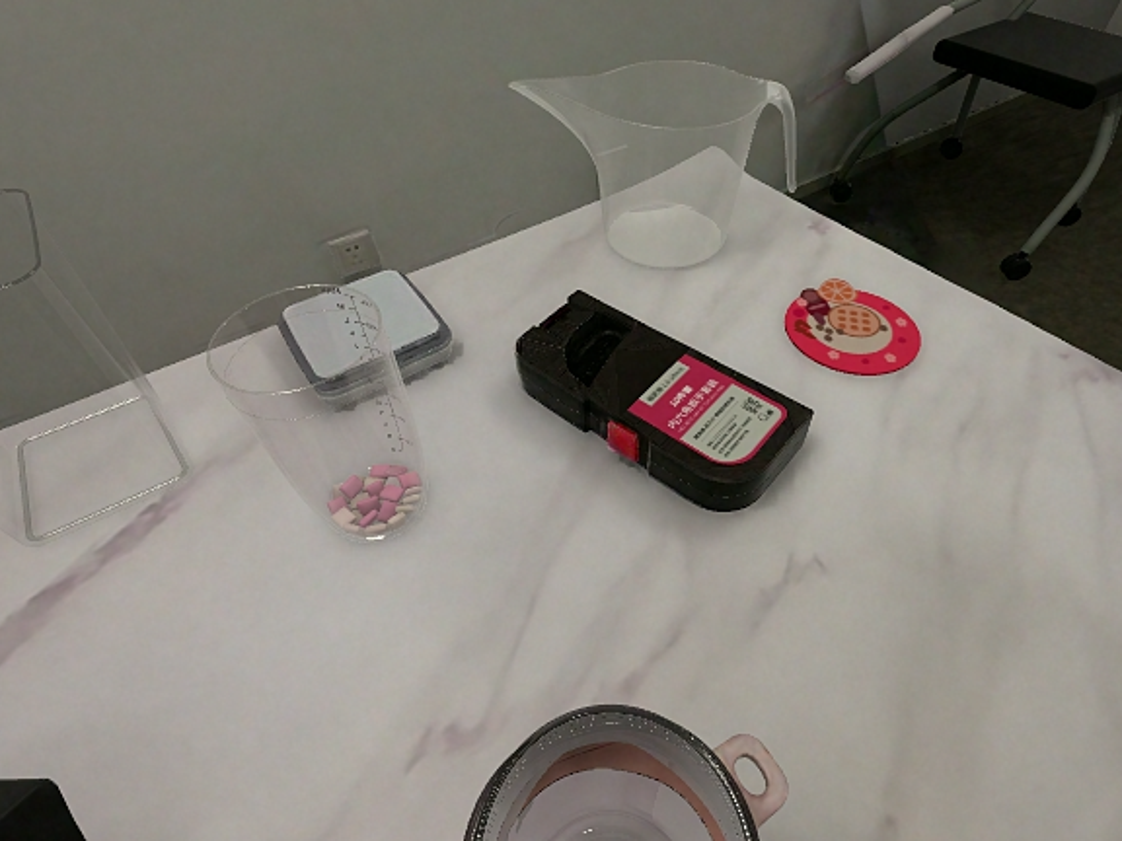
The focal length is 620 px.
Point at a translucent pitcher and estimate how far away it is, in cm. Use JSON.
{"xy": [661, 143], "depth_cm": 50.7}
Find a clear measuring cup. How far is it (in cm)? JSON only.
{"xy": [326, 427], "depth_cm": 31.0}
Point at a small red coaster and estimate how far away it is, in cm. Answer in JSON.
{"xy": [854, 343], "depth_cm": 52.9}
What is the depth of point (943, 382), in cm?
50.1
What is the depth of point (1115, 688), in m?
0.34
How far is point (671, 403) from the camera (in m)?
0.44
